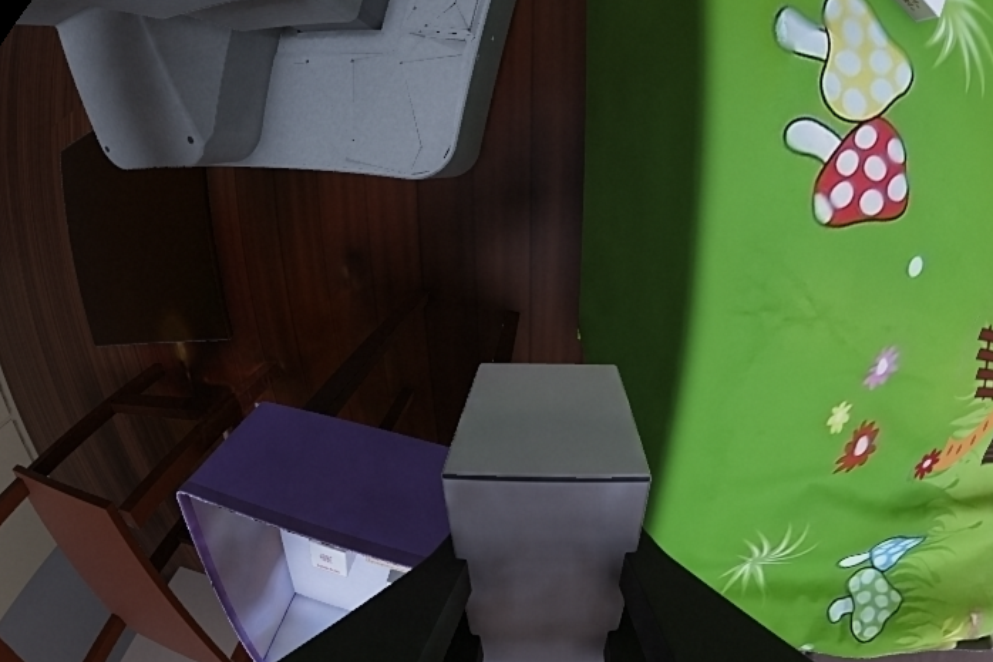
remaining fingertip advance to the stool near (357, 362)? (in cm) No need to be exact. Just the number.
36
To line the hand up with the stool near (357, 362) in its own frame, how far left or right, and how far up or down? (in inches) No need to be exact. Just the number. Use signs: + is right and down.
[-9, 5]
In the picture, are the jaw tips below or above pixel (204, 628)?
above
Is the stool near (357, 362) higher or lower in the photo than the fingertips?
higher
